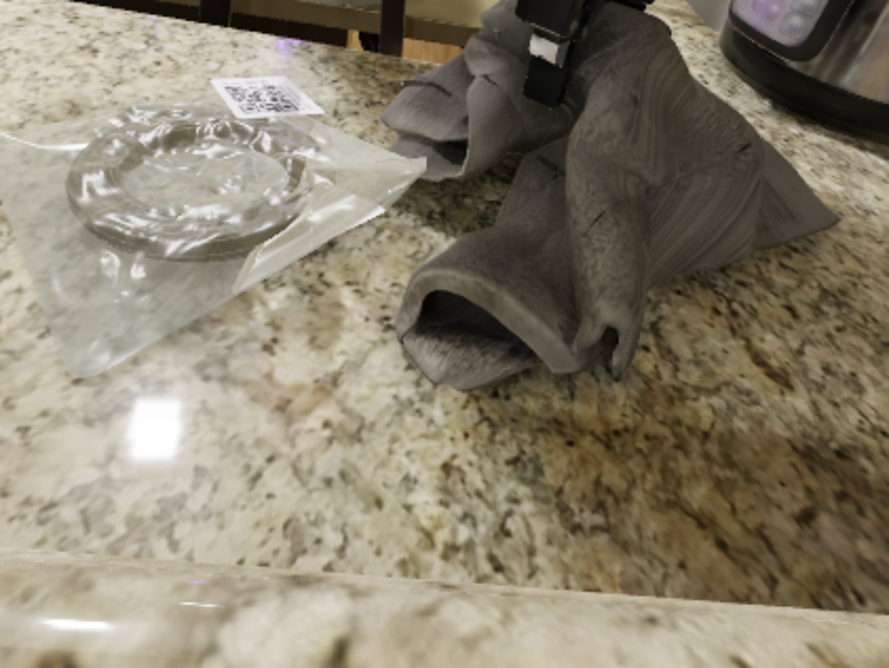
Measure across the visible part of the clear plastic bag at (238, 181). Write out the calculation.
Physical size ≈ 17.5 cm
Edge pixels: (25, 263), (356, 137)
Apparent size = √((356 - 25)² + (263 - 137)²) = 354 px
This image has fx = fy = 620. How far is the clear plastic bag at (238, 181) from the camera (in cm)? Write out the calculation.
Distance from the camera = focal length × physical size / apparent size = 620 × 17.5 / 354 = 30.6 cm
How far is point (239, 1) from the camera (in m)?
0.579
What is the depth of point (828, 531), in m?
0.244
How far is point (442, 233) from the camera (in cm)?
34.5
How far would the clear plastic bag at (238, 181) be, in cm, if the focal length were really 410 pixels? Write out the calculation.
Distance from the camera = focal length × physical size / apparent size = 410 × 17.5 / 354 = 20.3 cm
